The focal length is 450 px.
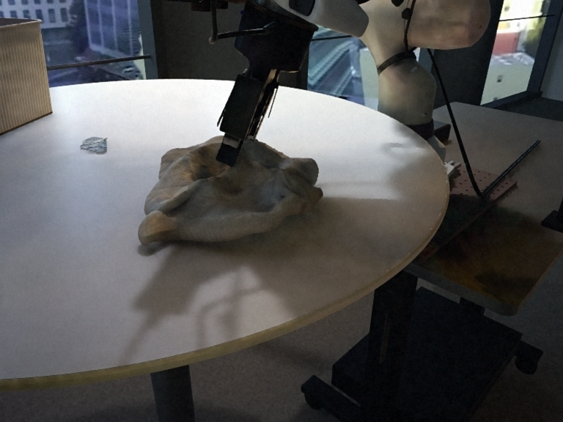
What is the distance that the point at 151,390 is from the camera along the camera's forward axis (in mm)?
1615

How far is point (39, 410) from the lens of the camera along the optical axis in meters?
1.53

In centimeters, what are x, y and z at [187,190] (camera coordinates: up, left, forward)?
(2.2, 9.7, 46.9)

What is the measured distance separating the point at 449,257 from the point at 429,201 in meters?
0.30

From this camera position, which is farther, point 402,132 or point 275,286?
point 402,132

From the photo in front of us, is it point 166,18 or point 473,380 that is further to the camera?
point 166,18

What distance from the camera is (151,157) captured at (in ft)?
2.14

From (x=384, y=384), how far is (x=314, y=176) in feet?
2.96

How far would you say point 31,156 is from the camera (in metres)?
0.65

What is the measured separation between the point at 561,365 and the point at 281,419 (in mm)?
1118

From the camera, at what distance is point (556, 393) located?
1.64 metres

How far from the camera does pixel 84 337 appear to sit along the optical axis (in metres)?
0.34

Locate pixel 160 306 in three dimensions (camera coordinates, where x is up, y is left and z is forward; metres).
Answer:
(-0.078, 0.098, 0.368)

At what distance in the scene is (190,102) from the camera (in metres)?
0.91

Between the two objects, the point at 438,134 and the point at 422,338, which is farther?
the point at 422,338

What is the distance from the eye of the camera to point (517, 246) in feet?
2.74

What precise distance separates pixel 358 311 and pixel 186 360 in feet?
5.83
